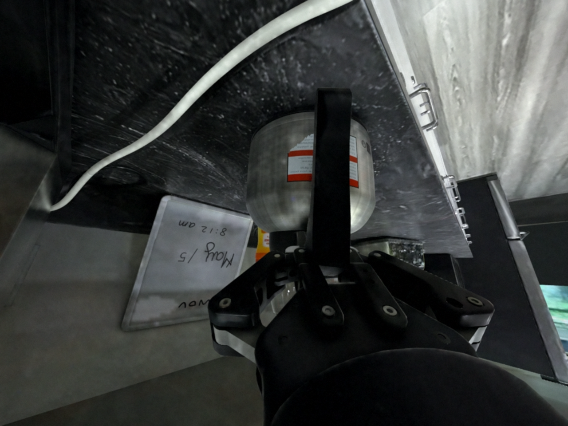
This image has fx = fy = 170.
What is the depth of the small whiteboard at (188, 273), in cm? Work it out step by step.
Real size ~ 35.2 cm
Opposite edges: (172, 323), (210, 205)
Apparent size = sqrt((210 - 172)**2 + (323 - 205)**2) = 124 px
Distance = focal length * real size / apparent size = 170 * 35.2 / 124 = 48.3 cm
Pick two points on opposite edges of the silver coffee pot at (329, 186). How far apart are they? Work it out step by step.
Real size ~ 13.7 cm
Opposite edges: (247, 183), (374, 183)
Apparent size = 374 - 247 = 127 px
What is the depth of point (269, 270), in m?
0.10
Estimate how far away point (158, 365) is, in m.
0.45
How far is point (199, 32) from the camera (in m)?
0.13
